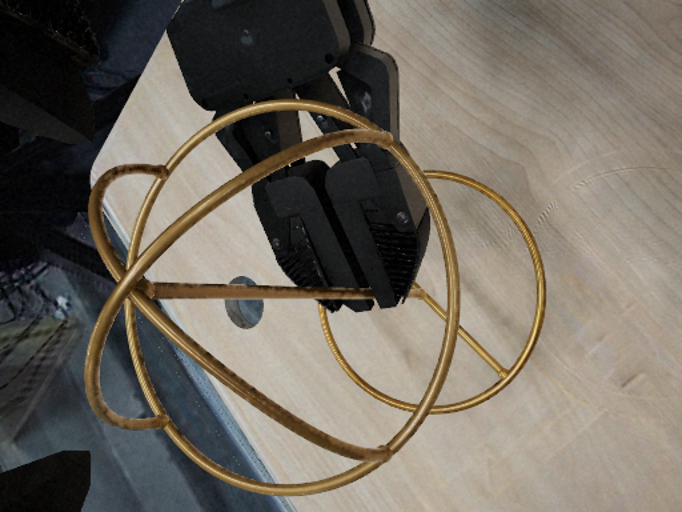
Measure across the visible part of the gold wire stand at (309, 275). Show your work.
Real size ~ 15.6 cm
Edge pixels: (211, 474), (382, 129)
Size in pixels = sqrt((382 - 211)**2 + (474 - 129)**2) = 385 px
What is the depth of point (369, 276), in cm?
33.2
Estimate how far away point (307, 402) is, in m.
0.544
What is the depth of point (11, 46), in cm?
12.7
